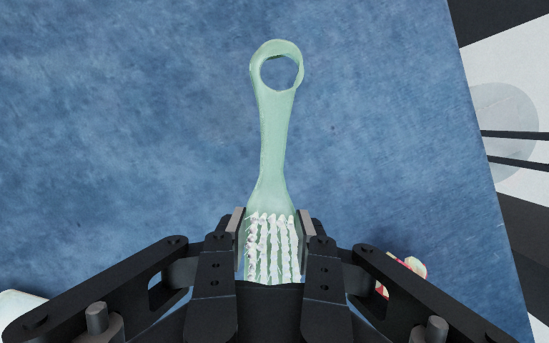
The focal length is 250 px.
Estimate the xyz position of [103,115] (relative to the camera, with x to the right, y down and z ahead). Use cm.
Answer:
(-16.2, -5.3, 23.6)

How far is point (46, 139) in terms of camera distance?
239 millimetres

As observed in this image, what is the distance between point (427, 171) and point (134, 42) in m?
0.305

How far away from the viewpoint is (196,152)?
0.244 m

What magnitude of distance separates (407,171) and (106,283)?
0.257 m

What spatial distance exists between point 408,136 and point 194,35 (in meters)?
0.223

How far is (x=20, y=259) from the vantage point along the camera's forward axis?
26.2 centimetres

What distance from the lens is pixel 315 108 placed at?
0.239 metres

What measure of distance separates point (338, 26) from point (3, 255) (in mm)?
405

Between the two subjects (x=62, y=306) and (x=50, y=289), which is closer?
(x=62, y=306)

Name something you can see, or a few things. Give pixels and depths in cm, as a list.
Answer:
- green brush [277,215]: 15.2 cm

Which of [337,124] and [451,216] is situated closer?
[337,124]

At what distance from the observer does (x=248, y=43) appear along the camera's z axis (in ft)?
0.743

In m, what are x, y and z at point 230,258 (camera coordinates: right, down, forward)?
(-0.016, 0.031, 0.088)

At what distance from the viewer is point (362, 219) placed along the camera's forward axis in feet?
0.857

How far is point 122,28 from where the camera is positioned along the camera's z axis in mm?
222

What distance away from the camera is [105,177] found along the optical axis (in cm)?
24.7

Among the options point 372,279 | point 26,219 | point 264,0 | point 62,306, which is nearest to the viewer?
point 62,306
